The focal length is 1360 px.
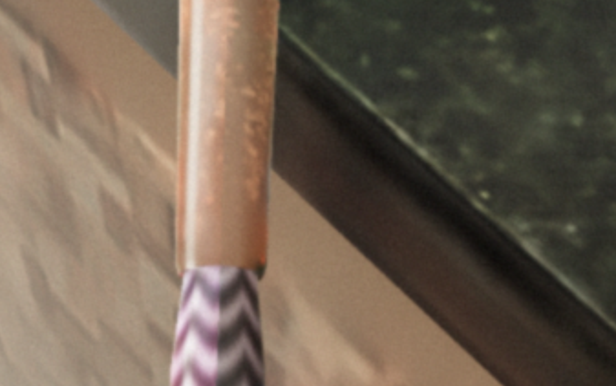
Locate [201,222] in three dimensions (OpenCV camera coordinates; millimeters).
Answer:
(-9, 2, 113)

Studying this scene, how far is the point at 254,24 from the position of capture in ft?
0.39

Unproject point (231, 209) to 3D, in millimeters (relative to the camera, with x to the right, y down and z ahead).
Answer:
(-6, 1, 113)

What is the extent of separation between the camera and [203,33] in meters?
0.12

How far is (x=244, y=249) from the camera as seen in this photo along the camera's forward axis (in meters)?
0.11

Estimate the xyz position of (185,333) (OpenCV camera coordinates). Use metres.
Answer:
(-0.010, 0.012, 0.111)

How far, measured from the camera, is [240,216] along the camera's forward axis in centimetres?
11.3

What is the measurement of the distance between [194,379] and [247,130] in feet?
0.07

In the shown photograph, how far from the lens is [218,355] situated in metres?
0.11

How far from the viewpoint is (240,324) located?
0.11 metres

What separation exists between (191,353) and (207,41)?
0.089ft

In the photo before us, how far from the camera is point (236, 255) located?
11.2 centimetres

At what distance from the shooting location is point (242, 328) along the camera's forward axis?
0.364 ft

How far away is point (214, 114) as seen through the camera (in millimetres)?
116
